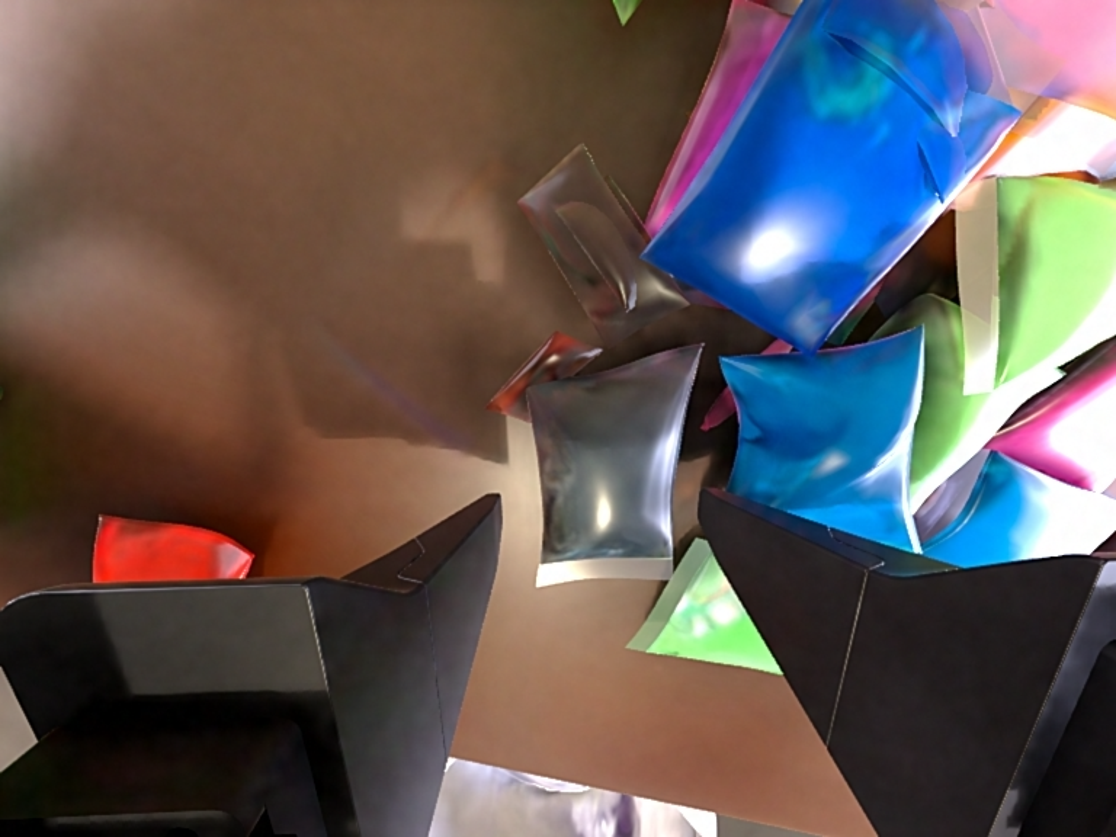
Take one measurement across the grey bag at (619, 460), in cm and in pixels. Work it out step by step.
Actual size ≈ 6.8 cm
Edge pixels: (615, 367), (626, 578)
Size in pixels = √((626 − 615)² + (578 − 367)²) = 211 px
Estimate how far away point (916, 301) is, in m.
0.102
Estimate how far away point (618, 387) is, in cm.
10.4
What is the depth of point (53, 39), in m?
0.092
